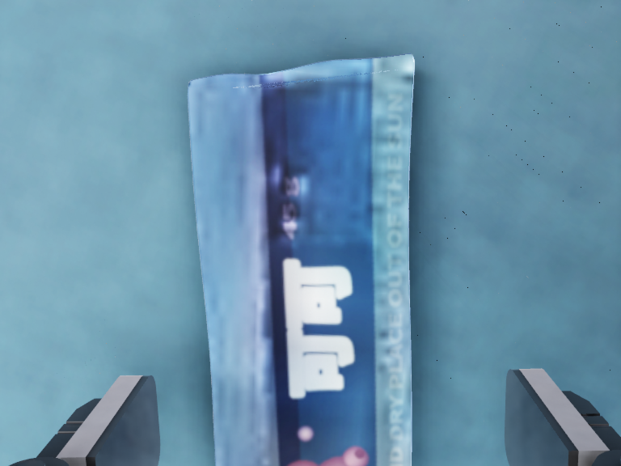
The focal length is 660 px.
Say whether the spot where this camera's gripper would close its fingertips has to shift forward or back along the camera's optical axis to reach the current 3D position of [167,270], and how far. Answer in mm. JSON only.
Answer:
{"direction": "forward", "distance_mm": 29}

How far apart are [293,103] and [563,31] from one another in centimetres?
7.3

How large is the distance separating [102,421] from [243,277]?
0.05 m

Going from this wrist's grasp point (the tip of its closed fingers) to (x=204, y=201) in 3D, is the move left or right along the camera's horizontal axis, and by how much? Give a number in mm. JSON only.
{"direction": "left", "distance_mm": 29}

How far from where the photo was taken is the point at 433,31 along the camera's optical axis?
167 millimetres

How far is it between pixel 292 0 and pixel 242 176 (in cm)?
5.0

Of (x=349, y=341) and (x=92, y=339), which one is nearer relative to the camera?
(x=349, y=341)

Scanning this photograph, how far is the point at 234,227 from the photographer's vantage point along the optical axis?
15.2cm

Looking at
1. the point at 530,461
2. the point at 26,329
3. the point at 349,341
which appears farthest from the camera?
the point at 26,329

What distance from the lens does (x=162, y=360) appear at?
0.599 ft

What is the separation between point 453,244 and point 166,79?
0.285 ft

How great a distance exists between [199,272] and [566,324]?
10.1cm

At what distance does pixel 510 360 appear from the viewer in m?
0.18

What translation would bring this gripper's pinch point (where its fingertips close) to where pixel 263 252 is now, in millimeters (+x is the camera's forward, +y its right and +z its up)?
(4, -15, 35)

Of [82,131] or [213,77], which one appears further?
[82,131]

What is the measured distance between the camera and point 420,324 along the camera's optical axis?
0.18 m

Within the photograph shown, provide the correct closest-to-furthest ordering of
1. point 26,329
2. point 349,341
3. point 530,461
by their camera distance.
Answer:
point 530,461 → point 349,341 → point 26,329

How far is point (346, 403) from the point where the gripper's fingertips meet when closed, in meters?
0.01

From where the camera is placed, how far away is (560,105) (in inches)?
6.66

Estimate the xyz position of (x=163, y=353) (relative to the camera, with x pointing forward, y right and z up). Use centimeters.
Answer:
(18.2, -4.1, -3.4)

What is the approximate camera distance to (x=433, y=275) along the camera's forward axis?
17.7cm

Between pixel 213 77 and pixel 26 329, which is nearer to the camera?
pixel 213 77

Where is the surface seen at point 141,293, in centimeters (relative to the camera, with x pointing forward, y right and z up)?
(17.9, -4.6, -1.6)

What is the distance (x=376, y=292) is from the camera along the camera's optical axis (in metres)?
0.15

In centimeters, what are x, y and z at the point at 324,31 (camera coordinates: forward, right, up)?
(16.7, 0.4, 5.1)

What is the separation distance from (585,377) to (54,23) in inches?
6.69

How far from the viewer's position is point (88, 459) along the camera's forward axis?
0.358 ft
